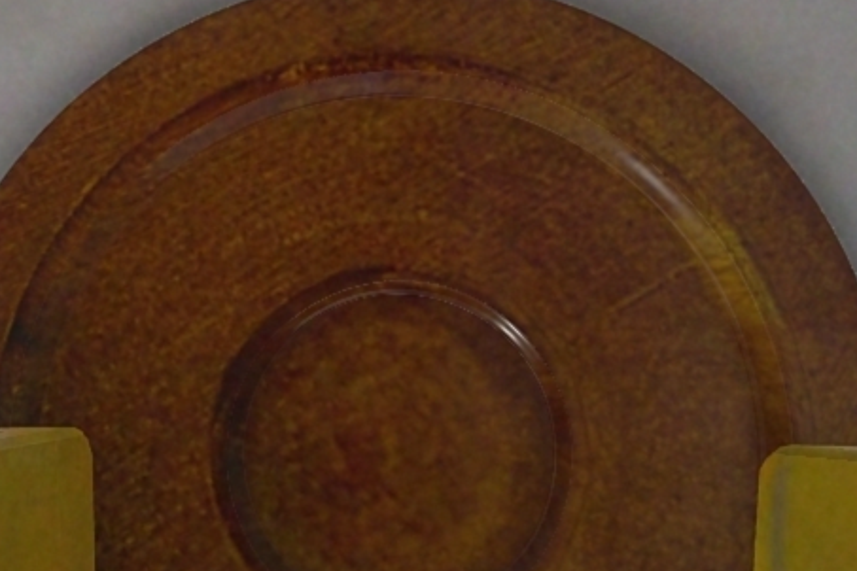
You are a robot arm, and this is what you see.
Relative to the hand, does point (210,69) fall on the left or right?
=> left
to reach point (97,362) do the jaws go right?
=> no
